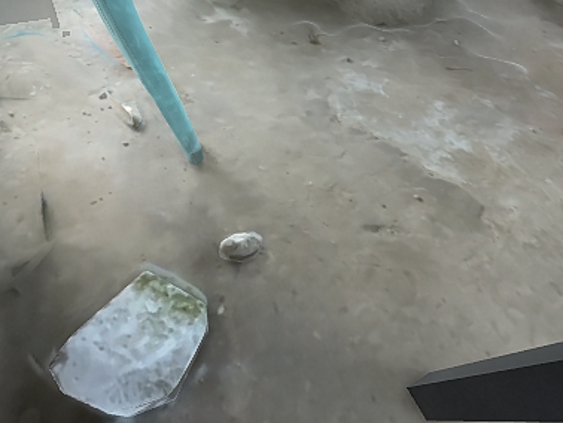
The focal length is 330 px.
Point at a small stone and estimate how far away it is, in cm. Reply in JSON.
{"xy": [233, 245], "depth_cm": 53.0}
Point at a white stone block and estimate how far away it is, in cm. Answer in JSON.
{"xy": [151, 325], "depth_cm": 43.9}
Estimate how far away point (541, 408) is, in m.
0.277
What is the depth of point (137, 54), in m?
0.519
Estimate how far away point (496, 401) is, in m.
0.320
